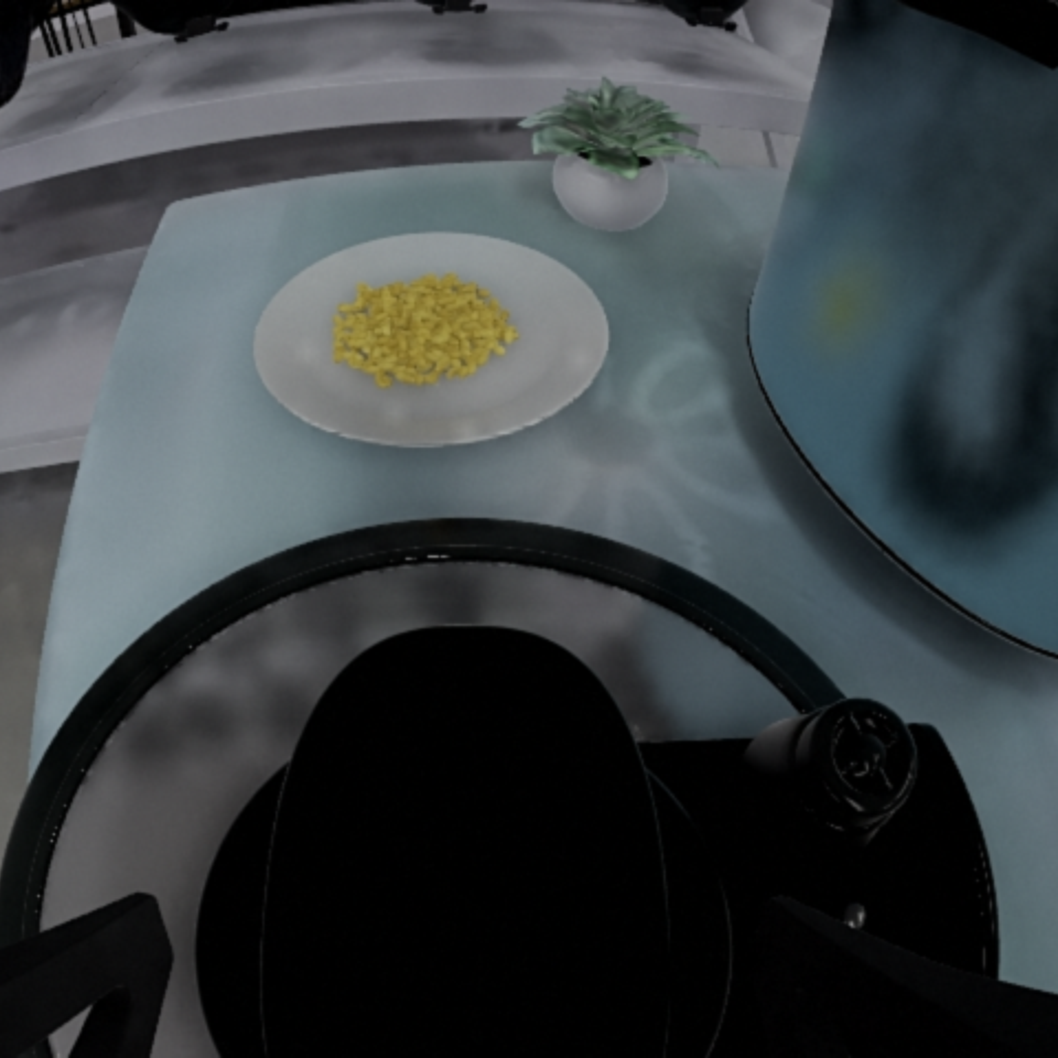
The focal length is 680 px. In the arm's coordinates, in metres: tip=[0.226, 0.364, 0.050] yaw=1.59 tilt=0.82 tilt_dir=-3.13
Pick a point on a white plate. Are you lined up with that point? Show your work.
White plate: pixel (300, 355)
Going straight down, the gripper lands at: (459, 952)
Error right in the picture: about -0.070 m
Error up in the picture: about 0.222 m
Picture right, in the arm's axes = (cos(yaw), sin(yaw)) = (cos(1.59), sin(1.59)) = (-0.019, 1.000)
Picture up, in the arm's axes = (-sin(yaw), cos(yaw)) = (-1.000, -0.019)
Move = error right * picture right + error up * picture up = -0.070 * (-0.019, 1.000) + 0.222 * (-1.000, -0.019) = (-0.221, -0.074) m
Target = tip + move = (0.226, 0.364) + (-0.221, -0.074) = (0.005, 0.290) m
Length of the move = sqrt((-0.221)^2 + (-0.074)^2) = 0.233 m
Lined up (within 0.02 m)? 0.233 >= 0.02, so no
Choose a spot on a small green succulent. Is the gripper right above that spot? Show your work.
Small green succulent: pixel (618, 124)
Going straight down, the gripper lands at: (459, 952)
Error right in the picture: about 0.081 m
Error up in the picture: about 0.362 m
Picture right, in the arm's axes = (cos(yaw), sin(yaw)) = (cos(1.59), sin(1.59)) = (-0.019, 1.000)
Picture up, in the arm's axes = (-sin(yaw), cos(yaw)) = (-1.000, -0.019)
Move = error right * picture right + error up * picture up = 0.081 * (-0.019, 1.000) + 0.362 * (-1.000, -0.019) = (-0.364, 0.074) m
Target = tip + move = (0.226, 0.364) + (-0.364, 0.074) = (-0.138, 0.438) m
Length of the move = sqrt((-0.364)^2 + 0.074^2) = 0.371 m
Lined up (within 0.02 m)? 0.371 >= 0.02, so no
